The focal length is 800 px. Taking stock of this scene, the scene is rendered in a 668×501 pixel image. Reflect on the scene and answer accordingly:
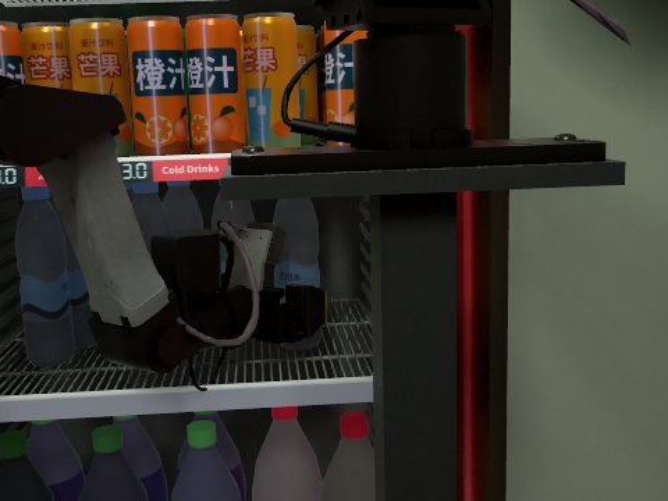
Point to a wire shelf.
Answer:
(48, 372)

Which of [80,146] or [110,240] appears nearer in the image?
[80,146]

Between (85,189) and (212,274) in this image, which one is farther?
(212,274)

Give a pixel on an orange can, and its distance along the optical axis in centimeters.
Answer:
(213,56), 78.2 centimeters

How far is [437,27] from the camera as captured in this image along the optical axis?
42.0cm

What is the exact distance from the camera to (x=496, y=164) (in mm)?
420

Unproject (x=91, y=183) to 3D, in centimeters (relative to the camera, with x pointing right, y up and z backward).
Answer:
(-20.7, 5.8, -67.5)

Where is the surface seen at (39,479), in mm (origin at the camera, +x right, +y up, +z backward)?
(-333, -259, -894)

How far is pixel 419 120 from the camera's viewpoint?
0.416 m

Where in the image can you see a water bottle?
(38,227)

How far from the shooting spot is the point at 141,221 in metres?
0.928

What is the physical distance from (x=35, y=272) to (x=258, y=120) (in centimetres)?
32.5

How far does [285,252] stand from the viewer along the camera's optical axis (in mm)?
947

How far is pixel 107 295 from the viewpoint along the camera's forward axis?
72.2cm

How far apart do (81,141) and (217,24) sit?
21.1 centimetres

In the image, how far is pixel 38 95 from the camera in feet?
1.981

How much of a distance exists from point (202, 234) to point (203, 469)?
0.273m

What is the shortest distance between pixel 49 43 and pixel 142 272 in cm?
25.6

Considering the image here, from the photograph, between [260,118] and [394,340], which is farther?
[260,118]

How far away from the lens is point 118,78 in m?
0.788
